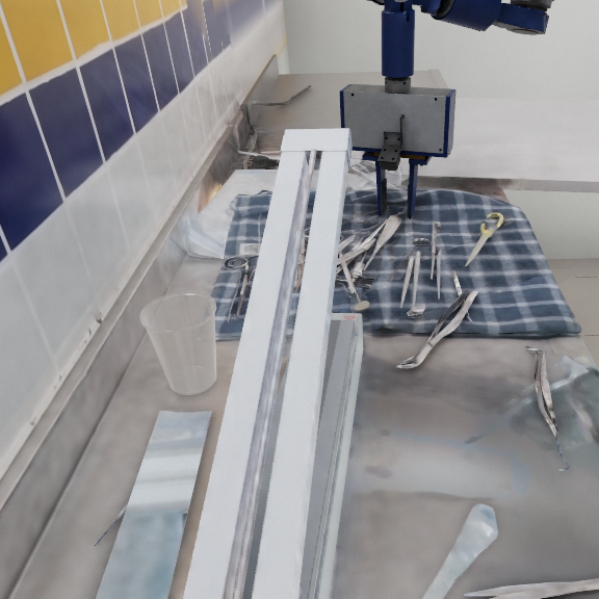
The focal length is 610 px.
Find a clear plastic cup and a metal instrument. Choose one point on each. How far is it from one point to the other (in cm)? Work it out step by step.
Clear plastic cup: at (180, 353), depth ≈ 57.1 cm
Metal instrument: at (556, 440), depth ≈ 53.9 cm
Difference across the image ≈ 34.9 cm
Depth difference = 57.1 − 53.9 = 3.2 cm
Total distance = √(difference across the image² + depth difference²) = √(34.9² + 3.2²) = 35.0 cm
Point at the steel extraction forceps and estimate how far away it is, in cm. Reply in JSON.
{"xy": [418, 356], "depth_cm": 64.1}
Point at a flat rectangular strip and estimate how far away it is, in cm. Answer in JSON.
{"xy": [153, 568], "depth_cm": 44.1}
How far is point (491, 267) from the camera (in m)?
0.809
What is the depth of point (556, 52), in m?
2.245
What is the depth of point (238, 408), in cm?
36.2
